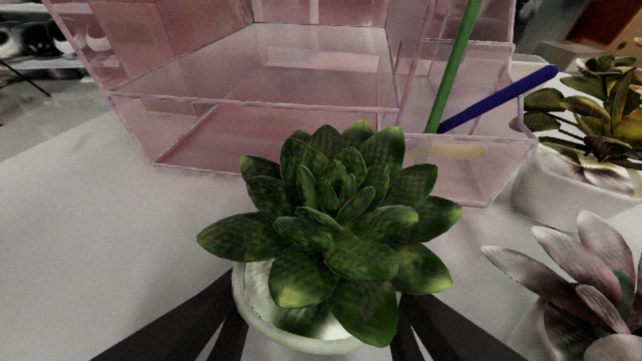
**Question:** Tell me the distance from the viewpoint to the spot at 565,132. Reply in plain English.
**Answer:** The depth is 6.5 inches.

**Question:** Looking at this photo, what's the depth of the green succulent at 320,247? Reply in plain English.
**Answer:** Somewhere near 2.2 inches.

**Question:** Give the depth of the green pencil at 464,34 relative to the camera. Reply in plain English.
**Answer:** I'd estimate 6.9 inches.

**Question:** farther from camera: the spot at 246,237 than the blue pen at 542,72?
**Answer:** No

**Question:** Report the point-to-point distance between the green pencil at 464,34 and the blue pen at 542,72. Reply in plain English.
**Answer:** Around 2.3 inches.

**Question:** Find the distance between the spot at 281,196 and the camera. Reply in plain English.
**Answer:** Depth: 2.8 inches.

